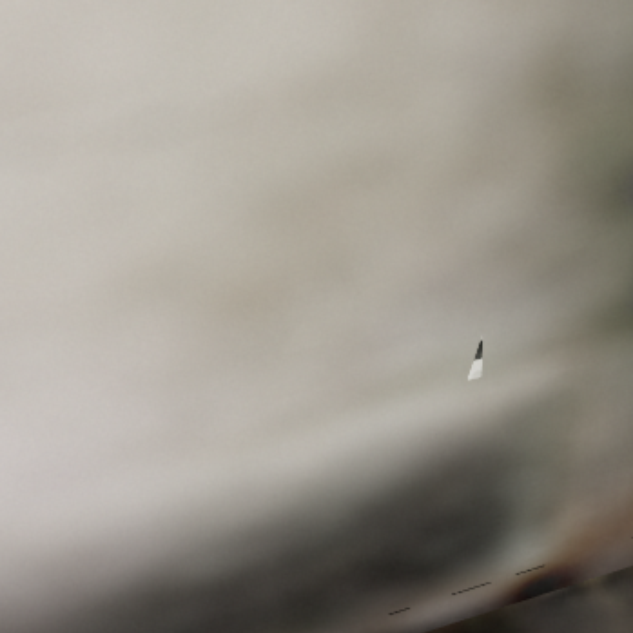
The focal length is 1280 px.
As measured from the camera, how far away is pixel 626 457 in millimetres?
2092

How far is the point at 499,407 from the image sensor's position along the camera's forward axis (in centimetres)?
190.5

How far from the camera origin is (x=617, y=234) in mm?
1748

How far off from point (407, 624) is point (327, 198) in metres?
0.951

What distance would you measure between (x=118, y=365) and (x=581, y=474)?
33.33 inches

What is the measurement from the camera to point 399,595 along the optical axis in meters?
2.141

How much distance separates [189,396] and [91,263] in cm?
26.7

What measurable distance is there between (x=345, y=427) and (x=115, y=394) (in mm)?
353

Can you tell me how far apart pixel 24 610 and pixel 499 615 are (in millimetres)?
849

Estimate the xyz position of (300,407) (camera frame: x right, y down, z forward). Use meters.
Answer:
(-0.022, 0.125, 1.769)

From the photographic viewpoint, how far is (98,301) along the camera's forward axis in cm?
154.2

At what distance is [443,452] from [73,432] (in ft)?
1.884

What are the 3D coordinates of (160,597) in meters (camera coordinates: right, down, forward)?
(-0.236, 0.425, 1.941)

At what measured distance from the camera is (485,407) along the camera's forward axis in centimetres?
189.5

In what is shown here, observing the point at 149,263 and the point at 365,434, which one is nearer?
the point at 149,263

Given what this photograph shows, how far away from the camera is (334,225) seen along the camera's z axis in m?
1.581

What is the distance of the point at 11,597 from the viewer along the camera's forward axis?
1834 mm

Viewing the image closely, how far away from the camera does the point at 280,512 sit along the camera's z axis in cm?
190.1

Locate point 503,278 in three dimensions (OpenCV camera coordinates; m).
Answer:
(0.253, -0.051, 1.732)
